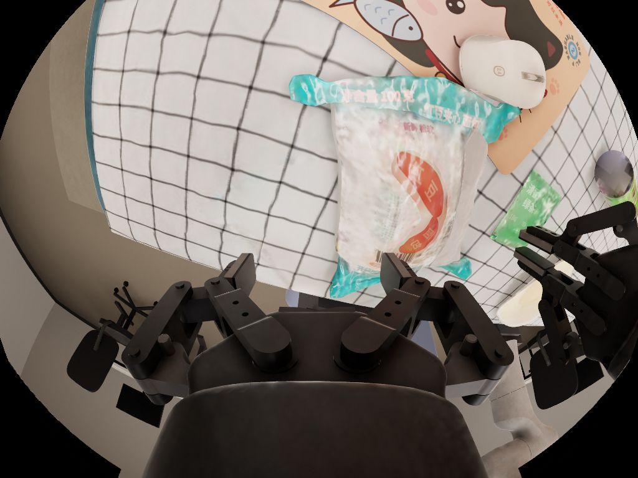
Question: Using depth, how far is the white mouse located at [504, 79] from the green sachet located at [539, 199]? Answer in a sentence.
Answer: I get 169 mm.

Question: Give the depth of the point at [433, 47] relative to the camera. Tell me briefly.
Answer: 113 mm from the camera.

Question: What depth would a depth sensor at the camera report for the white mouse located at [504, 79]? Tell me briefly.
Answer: Looks like 96 mm.

